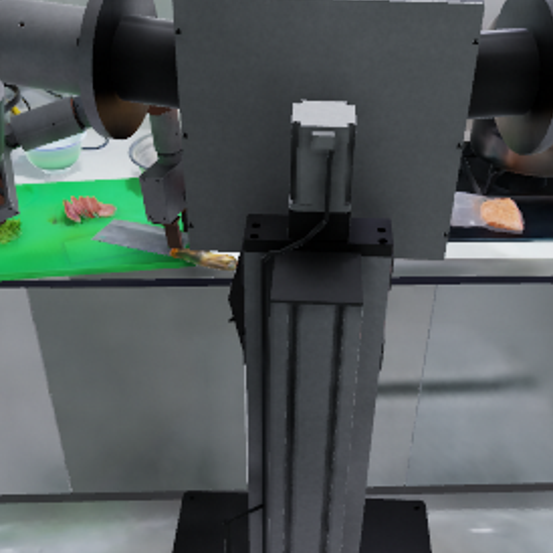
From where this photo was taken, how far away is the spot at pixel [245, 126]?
I'd say 32.0 inches.
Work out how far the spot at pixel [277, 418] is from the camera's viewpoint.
It's about 30.2 inches away.
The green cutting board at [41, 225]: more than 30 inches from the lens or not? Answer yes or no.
yes
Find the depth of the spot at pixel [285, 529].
34.5 inches from the camera.
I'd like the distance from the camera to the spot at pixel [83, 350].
Roughly 65.0 inches.
